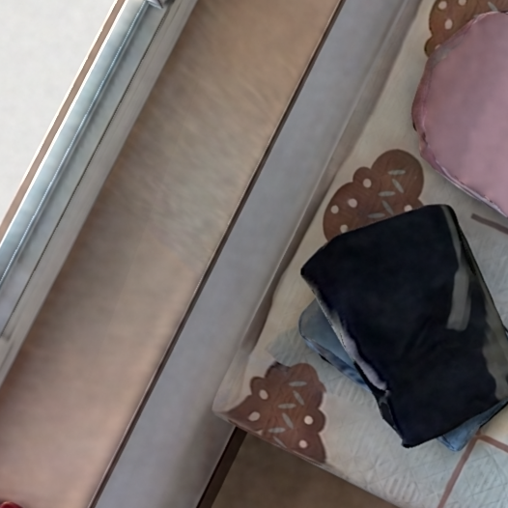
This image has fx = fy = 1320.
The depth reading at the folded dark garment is 7.0 feet.
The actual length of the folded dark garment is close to 1.2 feet.
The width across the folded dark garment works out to 0.8 feet.
